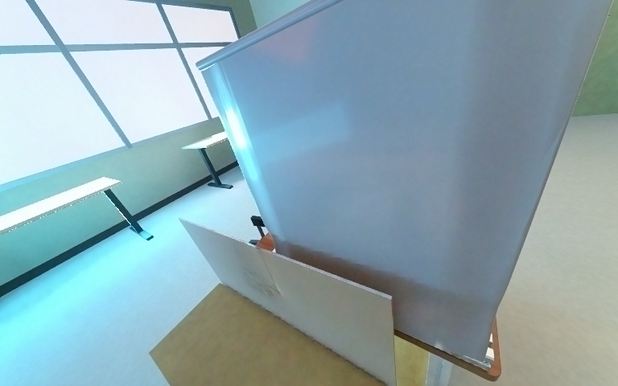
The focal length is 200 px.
Find the depth of the thin rectangular sheet located at (x=362, y=324).
(A) 13 inches (B) 20 inches
Answer:
(A)
i need the depth for point (x=352, y=39)
(A) 3 inches (B) 7 inches
Answer:
(B)
Is point (x=318, y=140) less than 7 inches away from where the picture was taken?
(A) Yes (B) No
Answer:
(B)
Measure how far point (x=319, y=367) and the thin rectangular sheet located at (x=362, y=324) are from each other.
(A) 19 inches (B) 9 inches
Answer:
(B)
Does point (x=237, y=68) sit beyond the 5 inches mark from the camera?
(A) Yes (B) No
Answer:
(A)
